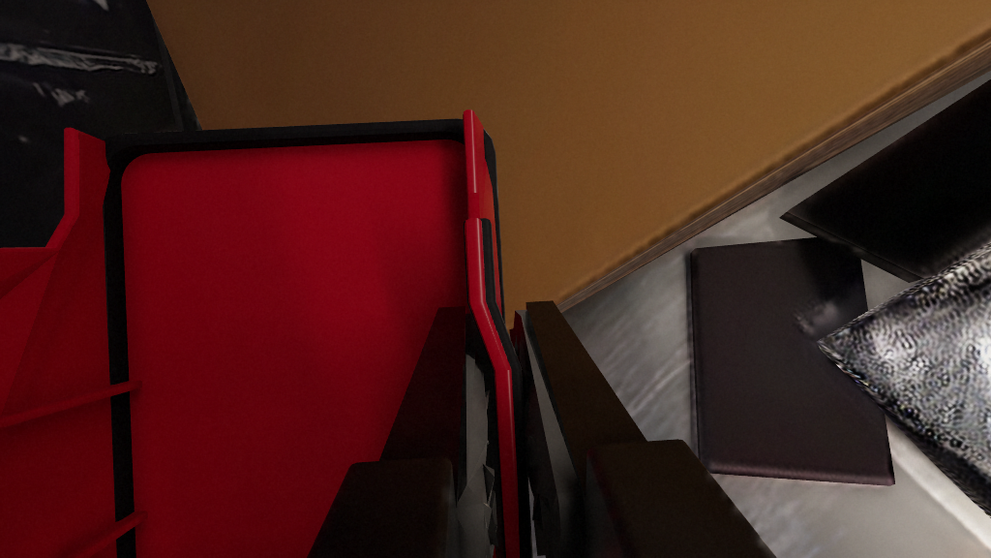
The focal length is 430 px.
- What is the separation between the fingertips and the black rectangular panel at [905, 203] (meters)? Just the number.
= 0.206
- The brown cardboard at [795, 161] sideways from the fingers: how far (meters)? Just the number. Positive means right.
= +0.125
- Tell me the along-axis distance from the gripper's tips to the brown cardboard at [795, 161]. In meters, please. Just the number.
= 0.109
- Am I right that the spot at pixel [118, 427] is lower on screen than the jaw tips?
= yes
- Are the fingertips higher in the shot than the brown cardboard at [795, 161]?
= no
